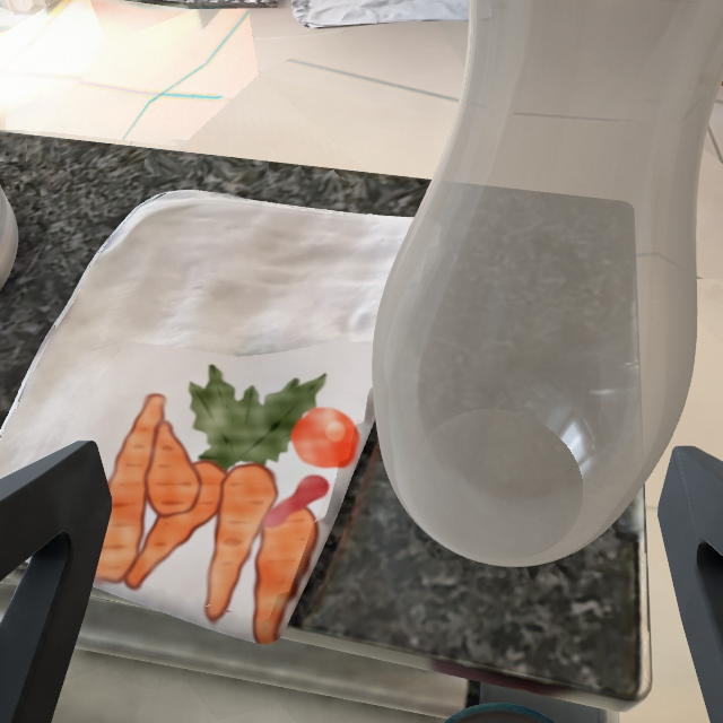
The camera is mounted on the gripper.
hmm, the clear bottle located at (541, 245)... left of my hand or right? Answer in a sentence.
Relative to the end effector, the clear bottle located at (541, 245) falls on the right.
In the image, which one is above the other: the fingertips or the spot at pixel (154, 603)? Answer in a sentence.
In the image, the fingertips are above the spot at pixel (154, 603).
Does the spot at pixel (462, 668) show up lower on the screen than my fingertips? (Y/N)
Y.
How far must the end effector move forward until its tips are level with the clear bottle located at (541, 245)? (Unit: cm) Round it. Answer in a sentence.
Along the gripper's pointing direction, the clear bottle located at (541, 245) lies ahead of the fingertips by 6 centimeters.
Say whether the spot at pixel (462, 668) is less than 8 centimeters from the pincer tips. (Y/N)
N
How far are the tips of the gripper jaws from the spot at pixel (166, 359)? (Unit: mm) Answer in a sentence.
The separation between the fingertips and the spot at pixel (166, 359) measures 218 millimeters.
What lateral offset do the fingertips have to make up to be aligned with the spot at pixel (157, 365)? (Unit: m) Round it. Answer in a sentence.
The side offset from the fingertips to the spot at pixel (157, 365) works out to 0.10 meters to the left.
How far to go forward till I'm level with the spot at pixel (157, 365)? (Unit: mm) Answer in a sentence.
Along where the gripper points, the separation between its tips and the spot at pixel (157, 365) is 170 millimeters.
